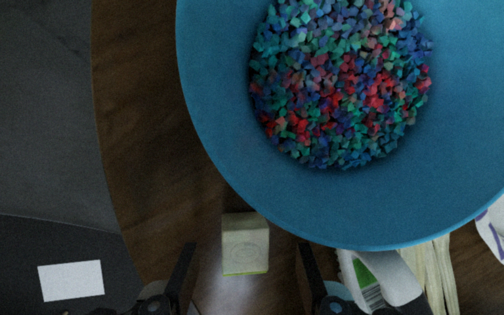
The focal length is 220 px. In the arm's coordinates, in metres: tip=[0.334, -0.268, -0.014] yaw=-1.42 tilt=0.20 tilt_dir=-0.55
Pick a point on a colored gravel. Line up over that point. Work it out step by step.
Colored gravel: pixel (369, 84)
Going straight down, the gripper lands at: (244, 233)
Gap right in the image ≈ 0.074 m
Gap up in the image ≈ 0.103 m
Image right, in the arm's axes = (cos(yaw), sin(yaw)) = (cos(-1.42), sin(-1.42)) = (0.150, -0.989)
Image up, in the arm's axes = (-sin(yaw), cos(yaw)) = (0.989, 0.150)
Move = gap right × image right + gap up × image up = 0.074 × (0.150, -0.989) + 0.103 × (0.989, 0.150) = (0.113, -0.058) m
Target = tip + move = (0.334, -0.268) + (0.113, -0.058) = (0.447, -0.326) m
Distance to move = √(0.113² + (-0.058)²) = 0.127 m
Already lined up (within 0.02 m)? 0.127 ≥ 0.02, so no
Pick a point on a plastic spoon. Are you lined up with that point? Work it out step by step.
Plastic spoon: pixel (441, 251)
Going straight down, the gripper lands at: (244, 233)
Gap right in the image ≈ 0.161 m
Gap up in the image ≈ -0.024 m
Image right, in the arm's axes = (cos(yaw), sin(yaw)) = (cos(-1.42), sin(-1.42)) = (0.150, -0.989)
Image up, in the arm's axes = (-sin(yaw), cos(yaw)) = (0.989, 0.150)
Move = gap right × image right + gap up × image up = 0.161 × (0.150, -0.989) + (-0.024) × (0.989, 0.150) = (0.000, -0.163) m
Target = tip + move = (0.334, -0.268) + (0.000, -0.163) = (0.334, -0.431) m
Distance to move = √(0.000² + (-0.163)²) = 0.163 m
Lined up (within 0.02 m)? 0.163 ≥ 0.02, so no
